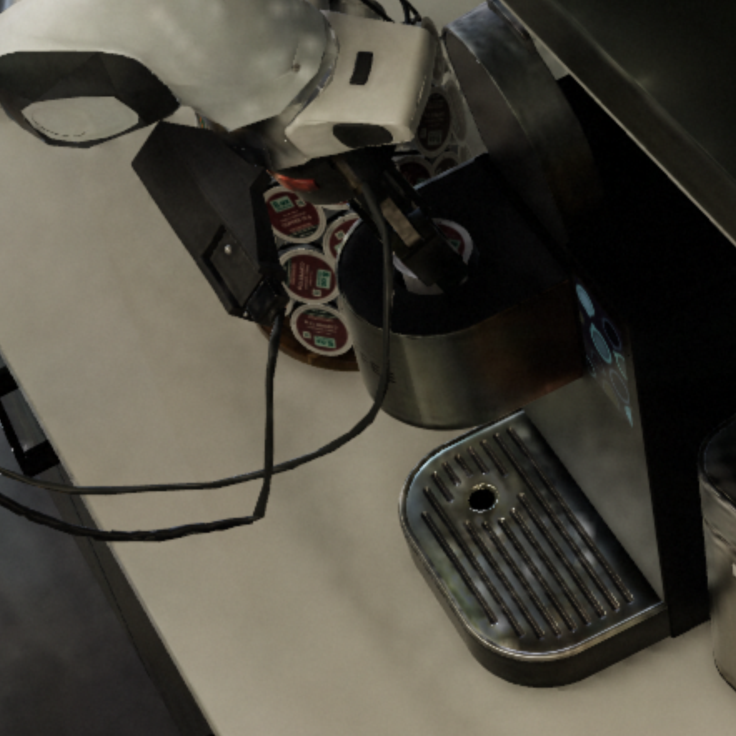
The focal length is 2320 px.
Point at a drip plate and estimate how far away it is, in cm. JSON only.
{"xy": [517, 583], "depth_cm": 156.8}
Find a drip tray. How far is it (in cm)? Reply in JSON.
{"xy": [578, 666], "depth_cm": 153.6}
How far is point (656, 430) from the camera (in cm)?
139.8
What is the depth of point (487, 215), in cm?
145.1
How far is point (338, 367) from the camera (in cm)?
177.3
